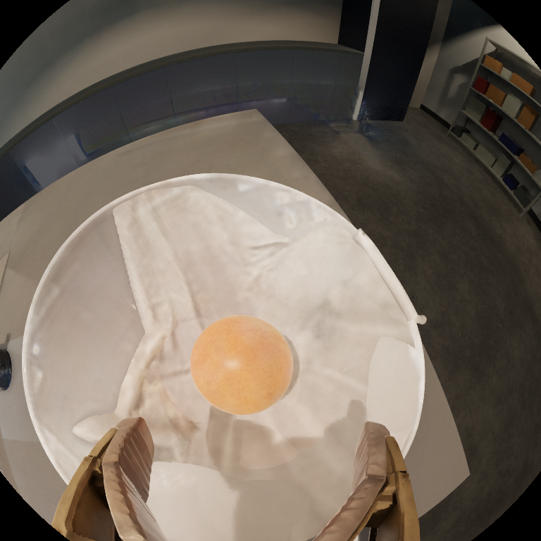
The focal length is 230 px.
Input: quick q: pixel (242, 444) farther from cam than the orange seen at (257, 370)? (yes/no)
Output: yes
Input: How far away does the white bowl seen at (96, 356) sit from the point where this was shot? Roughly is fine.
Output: 0.15 metres
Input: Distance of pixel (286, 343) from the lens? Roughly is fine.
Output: 0.18 metres
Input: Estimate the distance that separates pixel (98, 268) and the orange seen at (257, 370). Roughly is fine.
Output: 0.15 metres
